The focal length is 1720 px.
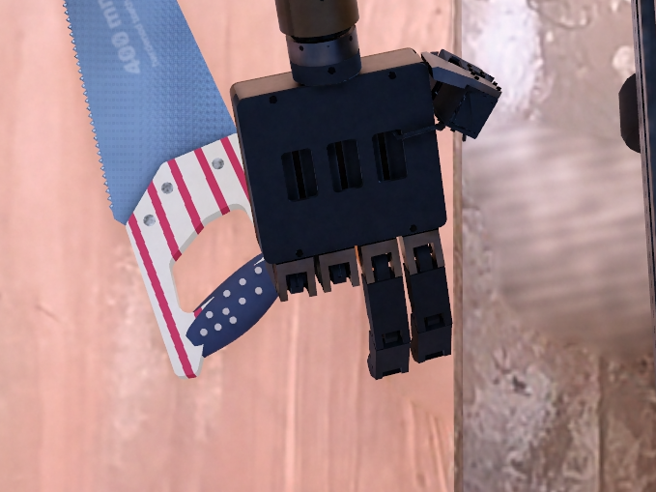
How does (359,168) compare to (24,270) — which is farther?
(24,270)

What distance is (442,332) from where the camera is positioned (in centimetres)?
120.4

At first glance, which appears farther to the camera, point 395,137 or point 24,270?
point 24,270

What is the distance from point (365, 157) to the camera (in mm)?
1111

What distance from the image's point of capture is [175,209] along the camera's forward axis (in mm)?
1285

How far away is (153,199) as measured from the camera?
4.225 ft

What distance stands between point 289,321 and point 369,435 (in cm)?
10.4

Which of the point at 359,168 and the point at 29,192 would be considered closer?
the point at 359,168

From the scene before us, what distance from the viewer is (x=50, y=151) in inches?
51.92

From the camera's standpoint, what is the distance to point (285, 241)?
3.693 feet

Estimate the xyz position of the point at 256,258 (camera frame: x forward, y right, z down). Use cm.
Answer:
(127.8, -5.3, 0.9)

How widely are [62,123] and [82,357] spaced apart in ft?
0.60

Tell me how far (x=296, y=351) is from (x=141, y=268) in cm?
13.0

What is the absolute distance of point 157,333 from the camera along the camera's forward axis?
128.7 cm

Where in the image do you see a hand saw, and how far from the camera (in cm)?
(158, 125), 130.9 cm

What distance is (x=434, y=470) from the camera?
1.26m

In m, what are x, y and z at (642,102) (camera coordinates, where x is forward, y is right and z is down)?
(1.156, 0.213, -0.097)

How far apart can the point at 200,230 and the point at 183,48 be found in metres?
0.14
